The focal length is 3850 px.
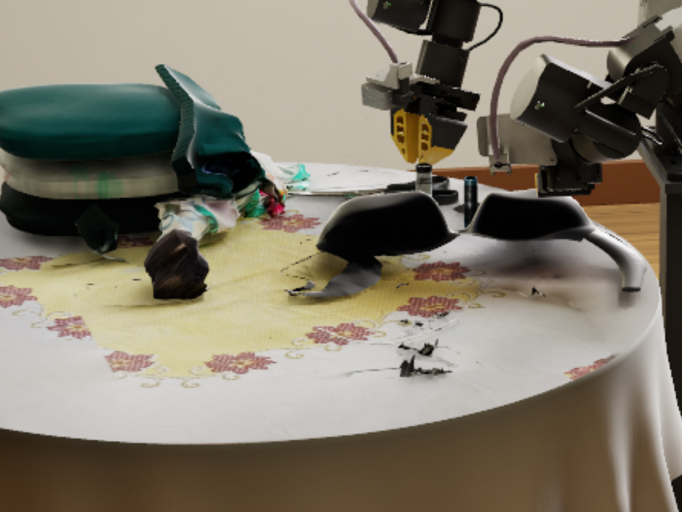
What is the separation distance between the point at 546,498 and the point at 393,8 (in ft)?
2.595

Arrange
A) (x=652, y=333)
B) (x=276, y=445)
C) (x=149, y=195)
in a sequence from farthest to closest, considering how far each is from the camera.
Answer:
(x=149, y=195) → (x=652, y=333) → (x=276, y=445)

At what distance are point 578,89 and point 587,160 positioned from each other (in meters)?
0.090

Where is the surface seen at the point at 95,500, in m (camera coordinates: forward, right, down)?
(3.758, -0.239, 0.238)

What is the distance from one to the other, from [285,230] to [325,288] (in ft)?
0.744

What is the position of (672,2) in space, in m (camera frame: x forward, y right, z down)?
(4.495, 0.386, -0.296)

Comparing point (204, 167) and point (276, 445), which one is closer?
point (276, 445)

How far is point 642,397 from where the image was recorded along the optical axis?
13.170ft

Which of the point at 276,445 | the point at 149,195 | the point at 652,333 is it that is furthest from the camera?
the point at 149,195

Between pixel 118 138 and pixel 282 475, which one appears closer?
pixel 282 475

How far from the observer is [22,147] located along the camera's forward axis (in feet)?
14.055

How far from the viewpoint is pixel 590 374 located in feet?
12.813

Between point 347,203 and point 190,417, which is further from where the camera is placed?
point 347,203

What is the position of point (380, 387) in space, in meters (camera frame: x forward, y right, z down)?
(3.873, 0.040, 0.132)

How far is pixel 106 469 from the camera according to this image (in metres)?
3.748

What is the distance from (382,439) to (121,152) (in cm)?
67.4

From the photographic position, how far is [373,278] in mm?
4180

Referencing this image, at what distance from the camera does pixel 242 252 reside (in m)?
4.287

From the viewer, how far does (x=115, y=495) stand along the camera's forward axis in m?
3.753

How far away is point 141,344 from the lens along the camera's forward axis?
4004mm

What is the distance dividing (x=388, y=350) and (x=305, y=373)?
0.352 ft

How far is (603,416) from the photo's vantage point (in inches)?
154.69

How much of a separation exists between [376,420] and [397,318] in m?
0.304
